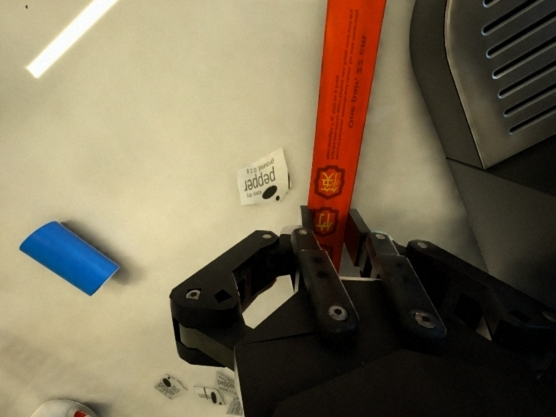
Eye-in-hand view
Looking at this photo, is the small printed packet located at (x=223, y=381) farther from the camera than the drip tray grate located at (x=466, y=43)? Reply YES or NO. YES
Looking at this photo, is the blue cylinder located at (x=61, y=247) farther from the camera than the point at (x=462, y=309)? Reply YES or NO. YES
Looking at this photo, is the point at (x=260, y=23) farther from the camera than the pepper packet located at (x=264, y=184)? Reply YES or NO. NO
